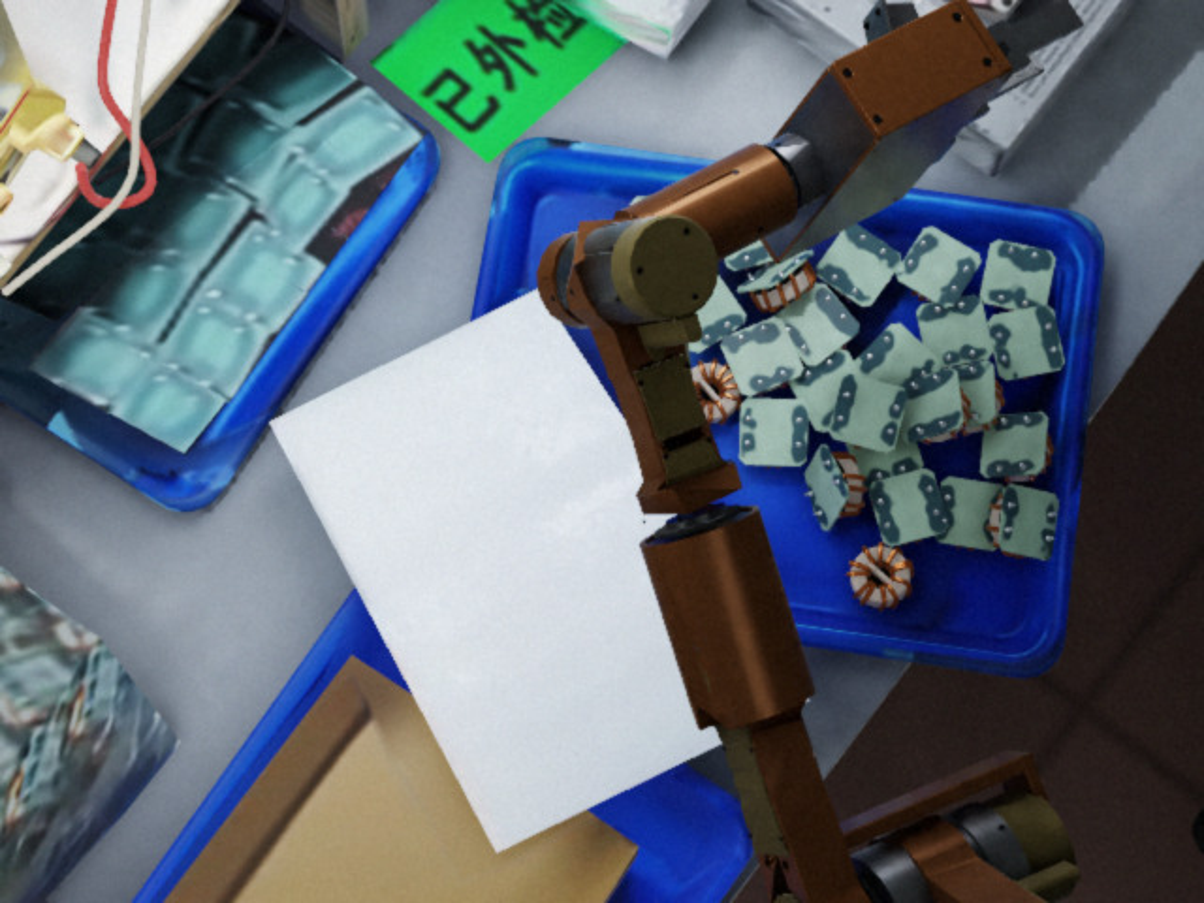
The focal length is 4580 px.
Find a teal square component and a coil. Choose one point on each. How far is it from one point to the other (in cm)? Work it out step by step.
Teal square component: at (243, 194), depth: about 243.3 cm
Coil: at (1029, 283), depth: about 244.7 cm
Offset across the image: about 42.1 cm
Depth offset = 244.7 - 243.3 = 1.4 cm
Total distance = sqrt(offset across the image^2 + depth offset^2) = sqrt(42.1^2 + 1.4^2) = 42.1 cm
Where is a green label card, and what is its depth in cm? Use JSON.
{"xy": [458, 70], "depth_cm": 248.3}
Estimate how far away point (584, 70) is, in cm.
248.5
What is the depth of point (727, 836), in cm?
237.0
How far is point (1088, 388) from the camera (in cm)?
243.0
